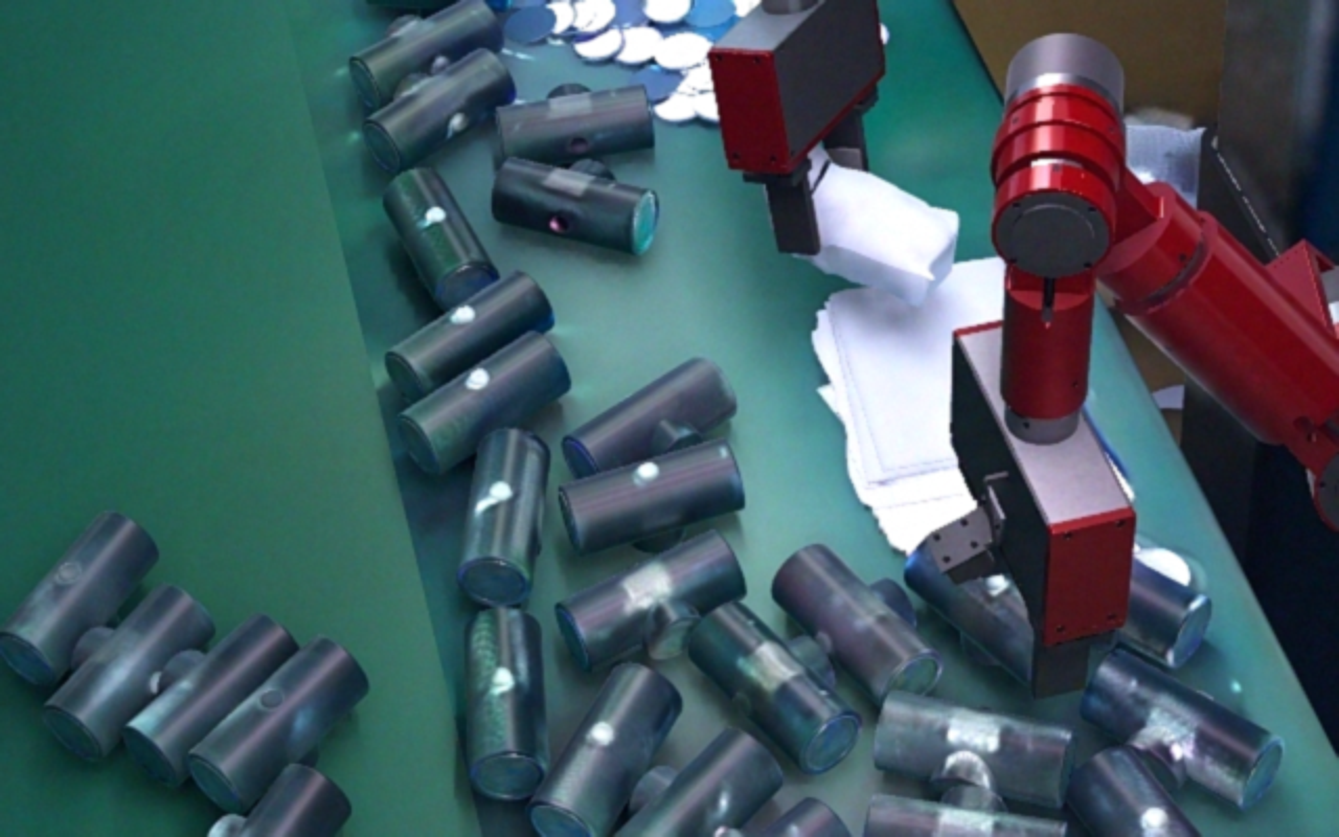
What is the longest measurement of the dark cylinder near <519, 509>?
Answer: Approx. 0.12 m
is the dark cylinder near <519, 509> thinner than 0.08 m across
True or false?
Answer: True
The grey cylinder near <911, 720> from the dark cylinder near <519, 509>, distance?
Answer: Approx. 0.29 m
